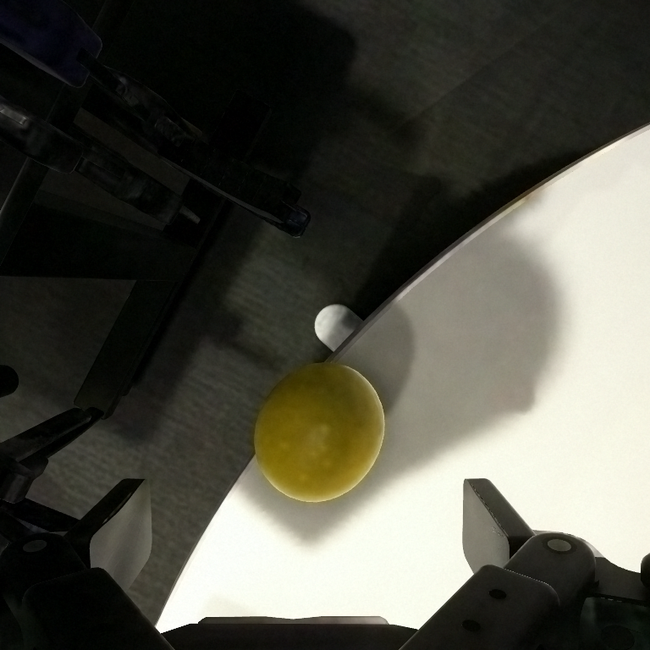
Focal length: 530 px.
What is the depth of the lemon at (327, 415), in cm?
21.6
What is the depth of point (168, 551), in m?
1.030
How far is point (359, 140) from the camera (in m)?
0.971
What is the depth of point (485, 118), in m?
0.970
